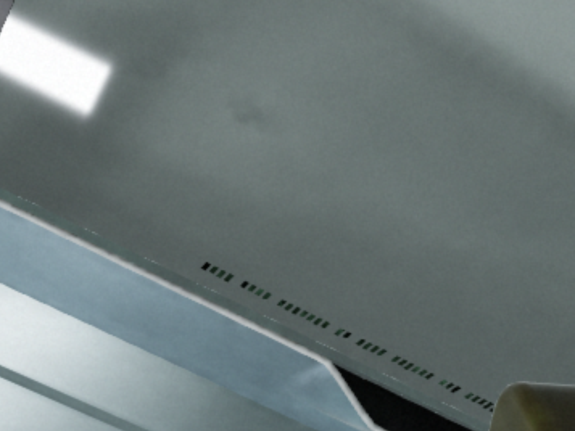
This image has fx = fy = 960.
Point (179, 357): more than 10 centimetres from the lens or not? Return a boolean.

true

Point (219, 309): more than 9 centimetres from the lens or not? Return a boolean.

true

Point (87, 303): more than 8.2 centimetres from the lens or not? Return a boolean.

true

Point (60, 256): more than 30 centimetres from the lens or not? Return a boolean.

false

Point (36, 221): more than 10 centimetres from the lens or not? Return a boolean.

true

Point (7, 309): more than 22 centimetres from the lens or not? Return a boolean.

false

